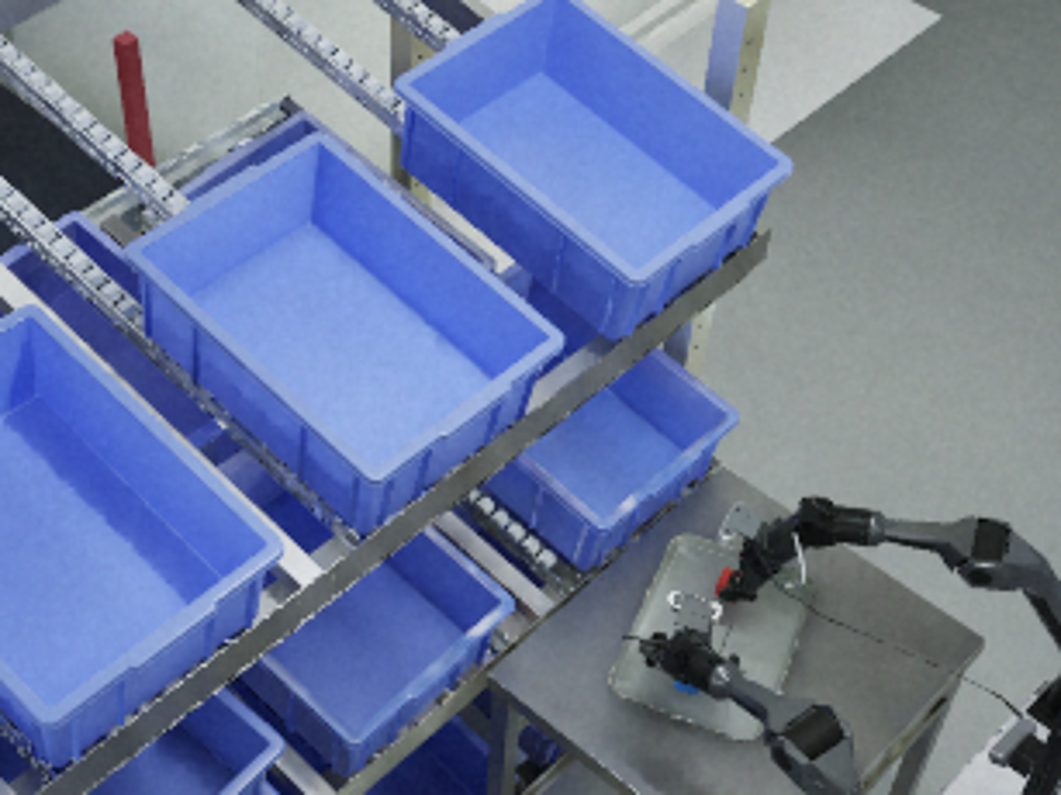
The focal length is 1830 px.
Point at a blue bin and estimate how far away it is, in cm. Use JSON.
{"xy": [374, 309], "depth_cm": 261.9}
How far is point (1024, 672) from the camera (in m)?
3.884
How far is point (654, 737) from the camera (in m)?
2.826
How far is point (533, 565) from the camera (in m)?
3.085
